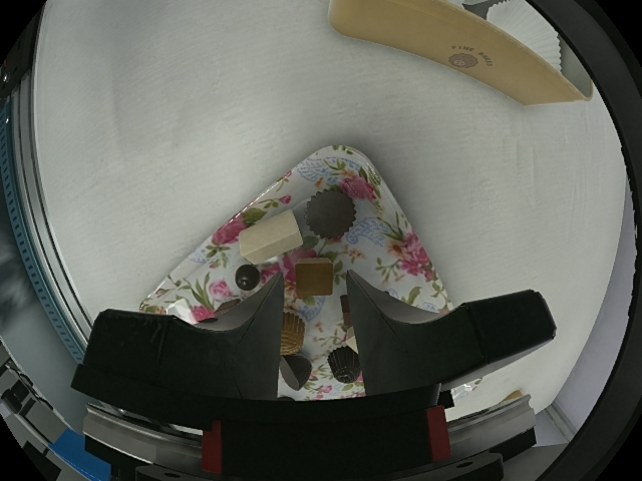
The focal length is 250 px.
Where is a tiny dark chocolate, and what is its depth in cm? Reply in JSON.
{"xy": [248, 273], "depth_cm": 15.3}
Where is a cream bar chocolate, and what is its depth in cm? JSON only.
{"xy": [279, 239], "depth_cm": 13.3}
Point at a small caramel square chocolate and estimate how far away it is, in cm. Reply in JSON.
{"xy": [317, 269], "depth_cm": 14.6}
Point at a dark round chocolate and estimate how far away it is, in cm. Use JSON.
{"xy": [336, 220], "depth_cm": 14.0}
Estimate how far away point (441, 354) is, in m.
0.039
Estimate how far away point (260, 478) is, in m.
0.020
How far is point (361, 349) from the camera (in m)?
0.112
